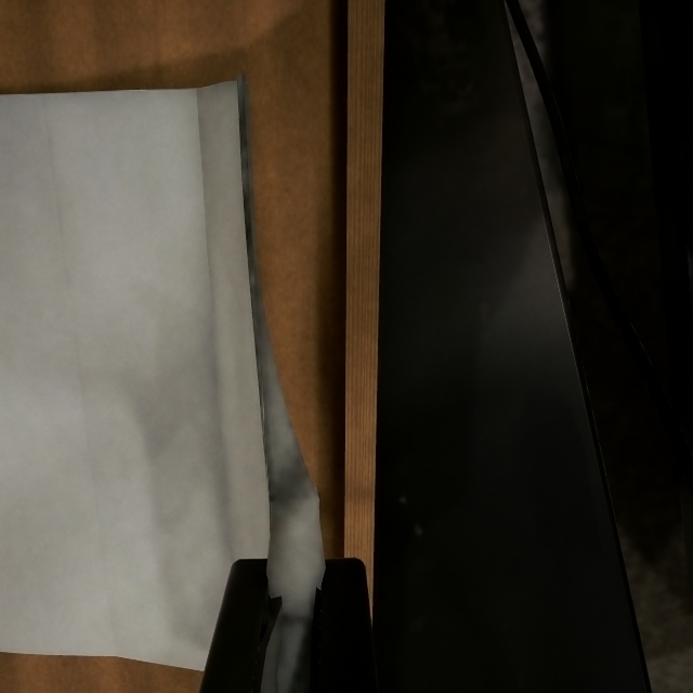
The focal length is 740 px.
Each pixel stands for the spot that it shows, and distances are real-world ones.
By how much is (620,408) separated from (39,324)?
0.542 metres

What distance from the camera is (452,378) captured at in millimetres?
216

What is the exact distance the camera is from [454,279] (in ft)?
0.678

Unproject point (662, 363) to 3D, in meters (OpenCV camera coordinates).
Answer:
(0.264, 0.014, 0.621)

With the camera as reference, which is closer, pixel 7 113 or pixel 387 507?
pixel 7 113

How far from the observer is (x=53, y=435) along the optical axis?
0.683ft

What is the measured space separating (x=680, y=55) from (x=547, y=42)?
13.5cm

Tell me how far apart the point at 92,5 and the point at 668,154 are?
0.380 metres

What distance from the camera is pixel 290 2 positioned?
0.581 feet

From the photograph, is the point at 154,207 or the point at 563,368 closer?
the point at 154,207

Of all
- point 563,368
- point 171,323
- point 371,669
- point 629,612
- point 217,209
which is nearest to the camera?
point 371,669

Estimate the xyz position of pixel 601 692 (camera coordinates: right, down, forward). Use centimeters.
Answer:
(8.6, 11.7, 25.0)

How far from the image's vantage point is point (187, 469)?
7.88 inches

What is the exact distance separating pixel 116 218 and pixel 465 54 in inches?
3.81

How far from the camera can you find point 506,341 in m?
0.212

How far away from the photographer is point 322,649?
92 millimetres

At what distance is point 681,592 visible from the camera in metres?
0.692
